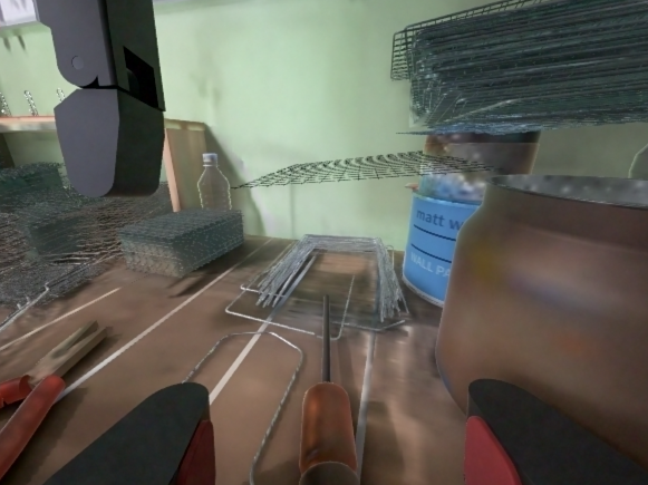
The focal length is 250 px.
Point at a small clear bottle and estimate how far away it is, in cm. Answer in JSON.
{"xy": [208, 184], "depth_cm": 39.8}
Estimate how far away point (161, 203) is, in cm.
41.8
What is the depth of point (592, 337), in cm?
9.4
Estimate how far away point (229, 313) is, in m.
0.245
